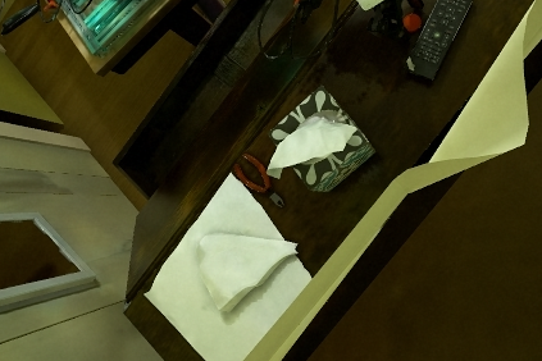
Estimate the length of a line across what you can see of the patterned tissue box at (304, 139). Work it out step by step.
Actual span ≈ 13.8 cm
Opposite edges: (285, 117), (339, 181)
Span in pixels = √((339 - 285)² + (181 - 117)²) = 84 px
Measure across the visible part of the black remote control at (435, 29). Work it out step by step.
Actual span ≈ 5.3 cm
Opposite edges: (425, 24), (453, 38)
Span in pixels = √((453 - 425)² + (38 - 24)²) = 31 px
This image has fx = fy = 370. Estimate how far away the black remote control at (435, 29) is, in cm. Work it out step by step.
Depth = focal length × actual span / span in pixels = 370 × 5.3 / 31 = 63.3 cm
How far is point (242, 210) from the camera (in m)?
0.71
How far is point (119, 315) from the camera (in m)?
1.34
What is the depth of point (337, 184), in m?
0.67
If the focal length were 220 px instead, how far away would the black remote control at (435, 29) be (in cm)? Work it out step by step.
Depth = focal length × actual span / span in pixels = 220 × 5.3 / 31 = 37.6 cm
